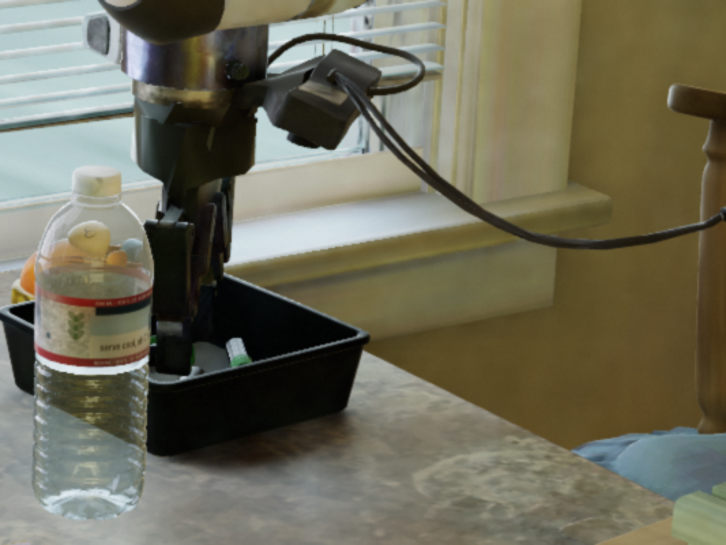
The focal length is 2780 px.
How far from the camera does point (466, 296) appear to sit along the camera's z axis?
7.698 ft

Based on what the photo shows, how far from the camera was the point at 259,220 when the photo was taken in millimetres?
2252

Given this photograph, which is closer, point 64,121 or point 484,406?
point 64,121

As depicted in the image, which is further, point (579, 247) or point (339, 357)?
point (339, 357)

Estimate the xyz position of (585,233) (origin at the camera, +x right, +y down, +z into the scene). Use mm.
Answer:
(195, -34, 2438)

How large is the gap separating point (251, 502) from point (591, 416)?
0.969m

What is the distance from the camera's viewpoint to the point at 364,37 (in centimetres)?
220.9

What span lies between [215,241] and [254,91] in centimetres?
12.0

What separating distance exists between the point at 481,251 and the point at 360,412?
62.9cm

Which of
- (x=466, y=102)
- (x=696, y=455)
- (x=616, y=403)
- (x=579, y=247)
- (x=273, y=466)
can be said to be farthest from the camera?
(x=616, y=403)

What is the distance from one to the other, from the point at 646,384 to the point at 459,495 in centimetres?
95.6

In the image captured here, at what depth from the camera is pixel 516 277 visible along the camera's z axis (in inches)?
93.49

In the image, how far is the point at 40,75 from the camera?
204.4cm

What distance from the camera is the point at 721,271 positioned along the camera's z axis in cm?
200.5

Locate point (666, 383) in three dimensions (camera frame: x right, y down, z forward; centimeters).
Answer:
(27.9, 10.2, 255.5)

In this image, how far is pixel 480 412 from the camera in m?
1.742

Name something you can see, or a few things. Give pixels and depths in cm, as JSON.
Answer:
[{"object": "rocking chair", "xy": [715, 401], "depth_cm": 202.3}, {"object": "window blind", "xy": [93, 113], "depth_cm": 207.9}]

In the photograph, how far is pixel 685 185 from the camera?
2.495m
